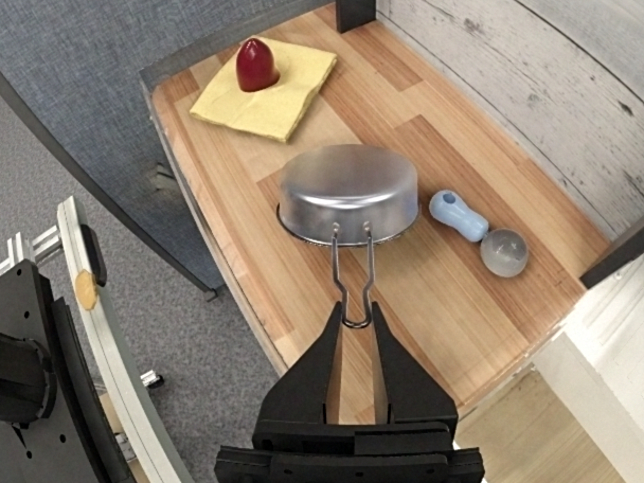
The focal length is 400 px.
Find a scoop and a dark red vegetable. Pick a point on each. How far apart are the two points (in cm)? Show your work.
Scoop: pixel (503, 249), depth ≈ 25.8 cm
Dark red vegetable: pixel (256, 66), depth ≈ 33.1 cm
Difference in the image plane ≈ 23.6 cm
Depth difference = 33.1 - 25.8 = 7.3 cm
Distance = √(difference in the image plane² + depth difference²) = √(23.6² + 7.3²) = 24.7 cm
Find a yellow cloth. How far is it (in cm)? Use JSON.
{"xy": [293, 96], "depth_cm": 34.4}
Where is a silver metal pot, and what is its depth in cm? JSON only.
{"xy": [331, 192], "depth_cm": 22.9}
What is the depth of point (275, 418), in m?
0.108
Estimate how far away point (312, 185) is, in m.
0.237
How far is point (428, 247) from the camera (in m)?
0.284
